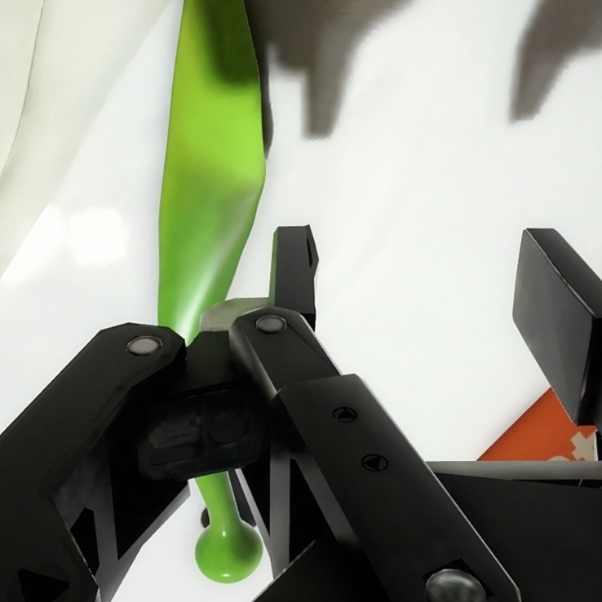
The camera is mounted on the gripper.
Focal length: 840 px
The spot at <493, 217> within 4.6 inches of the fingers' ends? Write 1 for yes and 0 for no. 1
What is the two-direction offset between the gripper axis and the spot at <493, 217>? 1.2 inches to the right, 0.4 inches down
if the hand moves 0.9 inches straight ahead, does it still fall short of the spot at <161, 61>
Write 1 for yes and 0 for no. 1
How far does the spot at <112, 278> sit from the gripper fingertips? 3.3 inches
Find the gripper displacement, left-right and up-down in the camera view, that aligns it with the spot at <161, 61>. 2.1 inches to the left, 1.3 inches up
